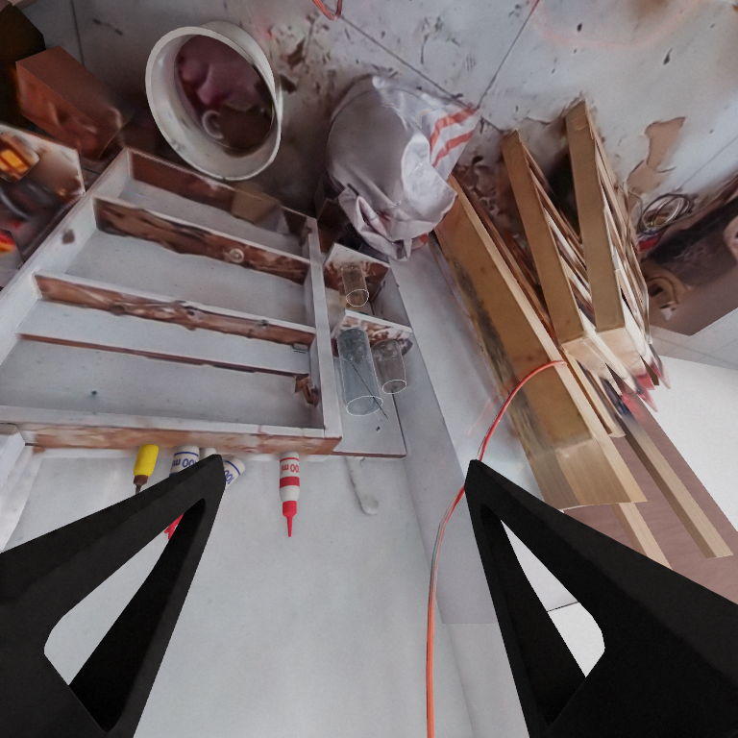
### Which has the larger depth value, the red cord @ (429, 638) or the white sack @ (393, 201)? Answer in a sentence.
As for the red cord @ (429, 638) and the white sack @ (393, 201), the farther away is the white sack.

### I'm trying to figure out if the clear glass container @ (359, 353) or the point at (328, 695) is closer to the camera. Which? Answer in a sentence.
Between the clear glass container @ (359, 353) and the point at (328, 695), the lens is nearest to the point at (328, 695).

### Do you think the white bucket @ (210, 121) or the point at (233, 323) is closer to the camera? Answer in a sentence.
From the camera's viewpoint, the closer of the white bucket @ (210, 121) and the point at (233, 323) is the point at (233, 323).

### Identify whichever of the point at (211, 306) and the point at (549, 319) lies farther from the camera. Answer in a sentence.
Seen from the camera, of the point at (211, 306) and the point at (549, 319) the further one is the point at (549, 319).

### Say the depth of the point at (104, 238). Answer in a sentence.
The point at (104, 238) is at a depth of 74.8 centimeters.

